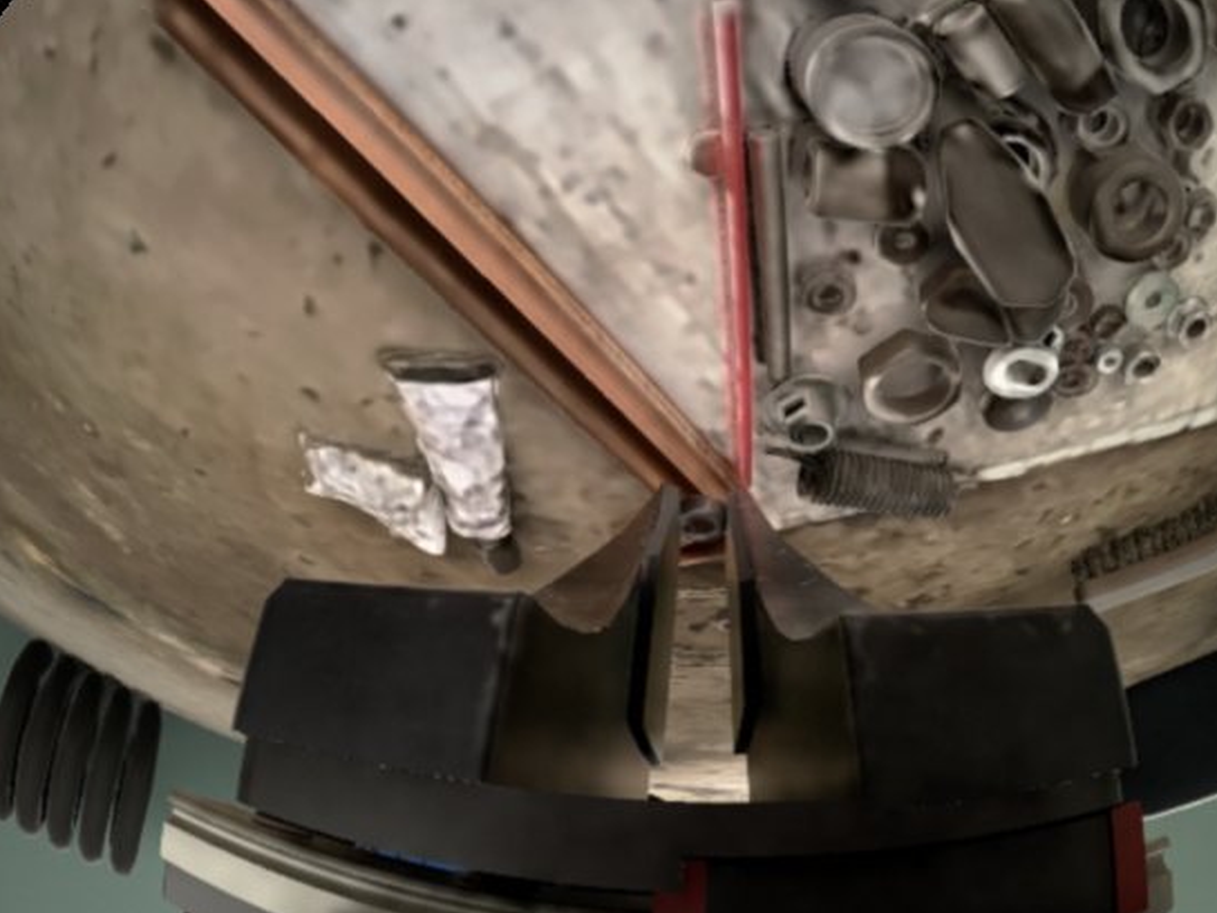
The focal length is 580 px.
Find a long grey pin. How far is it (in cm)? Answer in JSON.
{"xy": [775, 332], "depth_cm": 12.4}
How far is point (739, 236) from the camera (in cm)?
10.5
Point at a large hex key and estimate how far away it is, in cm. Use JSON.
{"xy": [435, 200], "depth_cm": 9.1}
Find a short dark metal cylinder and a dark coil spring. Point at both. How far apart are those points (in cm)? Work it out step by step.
Short dark metal cylinder: pixel (866, 186), depth: about 8.6 cm
Dark coil spring: pixel (873, 477), depth: about 15.4 cm
Offset across the image: about 5.2 cm
Depth offset = 15.4 - 8.6 = 6.8 cm
Straight-line distance = sqrt(offset across the image^2 + depth offset^2) = sqrt(5.2^2 + 6.8^2) = 8.6 cm
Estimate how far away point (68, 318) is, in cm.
11.3
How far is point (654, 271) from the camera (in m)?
0.120
